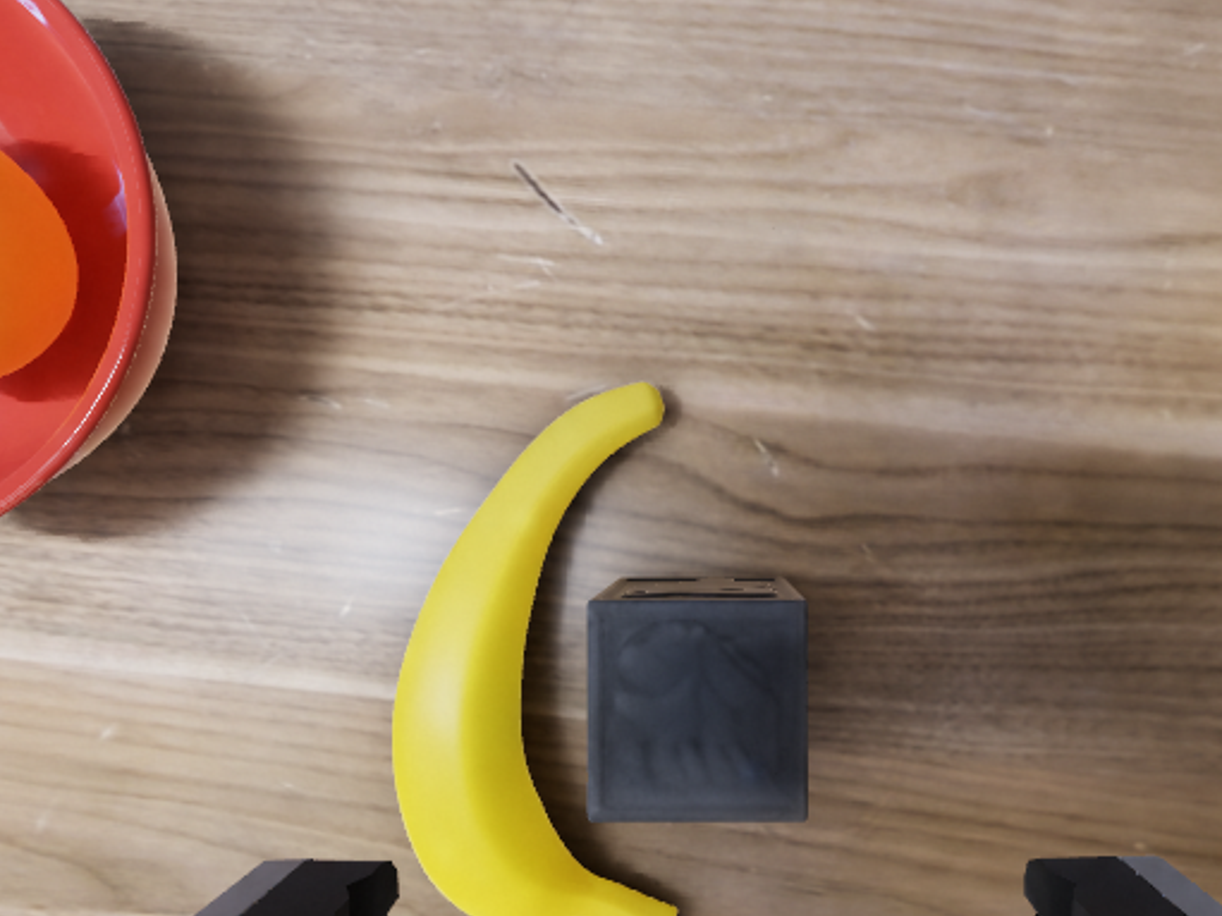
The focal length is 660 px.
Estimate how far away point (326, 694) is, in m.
0.218
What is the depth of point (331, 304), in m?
0.216
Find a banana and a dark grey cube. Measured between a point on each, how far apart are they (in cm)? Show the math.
Banana: pixel (455, 800), depth ≈ 18.4 cm
Dark grey cube: pixel (680, 754), depth ≈ 16.3 cm
Offset in the image plane ≈ 6.7 cm
Depth offset = 18.4 - 16.3 = 2.1 cm
Total distance = √(offset in the image plane² + depth offset²) = √(6.7² + 2.1²) = 7.0 cm
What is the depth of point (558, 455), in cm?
19.8
